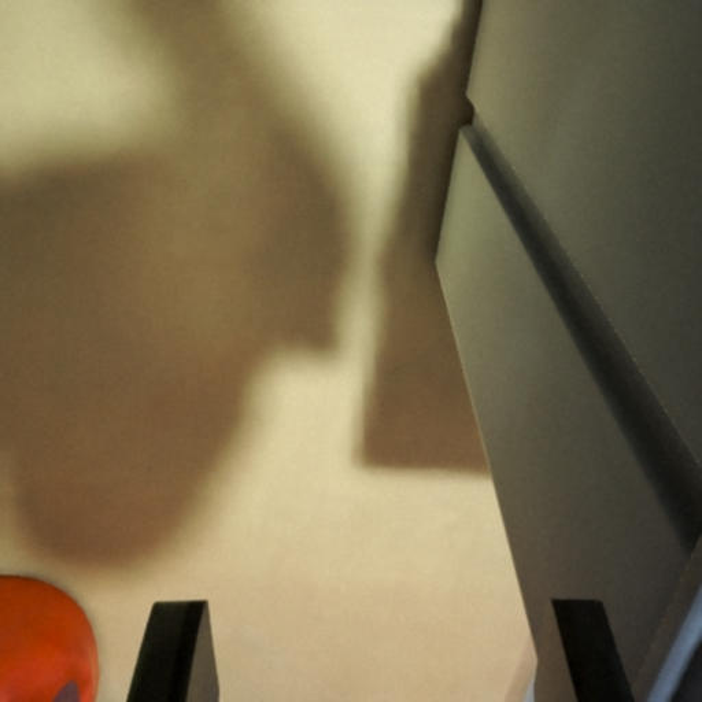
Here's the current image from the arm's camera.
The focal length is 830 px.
Q: how far forward must the claw go to be level with point column 683, row 34
In centimeters, please.
A: Roughly 12.6 centimeters.
Q: What planar nudge makes the fingers point straight at point column 683, row 34, in centimeters?
A: You'd go 7.5 centimeters right and 5.9 centimeters up.
Q: Based on this wrist cam shot, is point column 10, row 143 left of where the TCP is now? Return a boolean.
A: True
Q: Still short of point column 10, row 143 after the jaws advance 80 centimeters straight ahead? Return a boolean.
A: False
Q: Find: distance between gripper tips and point column 421, row 424. In centimeters, please.
A: About 44.5 centimeters straight-line.
